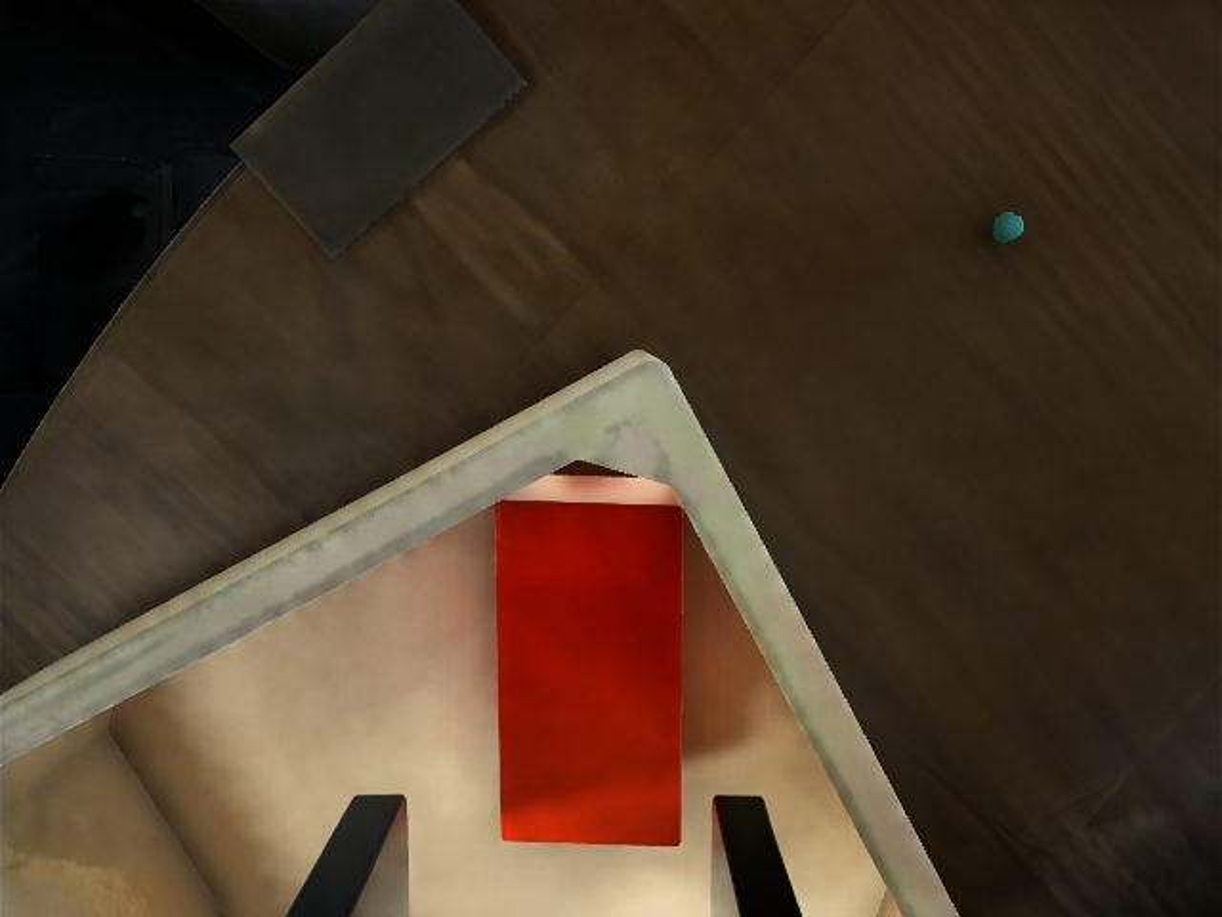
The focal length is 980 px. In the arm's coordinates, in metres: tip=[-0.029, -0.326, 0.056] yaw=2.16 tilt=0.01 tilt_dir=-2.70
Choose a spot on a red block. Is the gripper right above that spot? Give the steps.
Red block: at (560, 702)
Where the gripper would land: (565, 780)
Gap right in the image ~ -0.001 m
Gap up in the image ~ 0.014 m
Image right, in the arm's axes = (cos(yaw), sin(yaw)) = (cos(2.16), sin(2.16)) = (-0.556, 0.831)
Image up, in the arm's axes = (-sin(yaw), cos(yaw)) = (-0.831, -0.556)
Move = gap right * image right + gap up * image up = -0.001 * (-0.556, 0.831) + 0.014 * (-0.831, -0.556) = (-0.011, -0.009) m
Target = tip + move = (-0.029, -0.326) + (-0.011, -0.009) = (-0.040, -0.335) m
Length of the move = sqrt((-0.011)**2 + (-0.009)**2) = 0.014 m
Lined up (within 0.02 m)? 0.014 < 0.02, so yes
